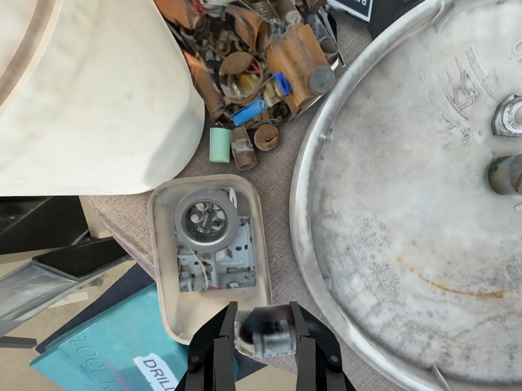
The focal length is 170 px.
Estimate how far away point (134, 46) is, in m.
0.095
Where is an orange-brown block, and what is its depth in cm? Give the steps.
Position in the image: (311, 69)
Edge pixels: (286, 78), (325, 58)
Apparent span = sqrt((325 - 286)^2 + (78 - 58)^2) = 44 px
Physical span ≈ 4.3 cm
Distance from the camera = focal length * physical span / apparent span = 170 * 4.3 / 44 = 16.6 cm
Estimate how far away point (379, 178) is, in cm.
18.4
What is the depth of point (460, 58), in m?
0.169
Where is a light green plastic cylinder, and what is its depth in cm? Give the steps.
Position in the image: (222, 155)
Edge pixels: (219, 161), (220, 128)
Apparent span = sqrt((220 - 219)^2 + (161 - 128)^2) = 33 px
Physical span ≈ 3.4 cm
Distance from the camera = focal length * physical span / apparent span = 170 * 3.4 / 33 = 17.5 cm
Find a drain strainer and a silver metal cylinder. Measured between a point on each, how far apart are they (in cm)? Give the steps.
Drain strainer: at (200, 225), depth ≈ 16.7 cm
Silver metal cylinder: at (260, 336), depth ≈ 11.1 cm
Difference in the image plane ≈ 8.8 cm
Depth difference = 16.7 - 11.1 = 5.6 cm
Distance = sqrt(difference in the image plane^2 + depth difference^2) = sqrt(8.8^2 + 5.6^2) = 10.4 cm
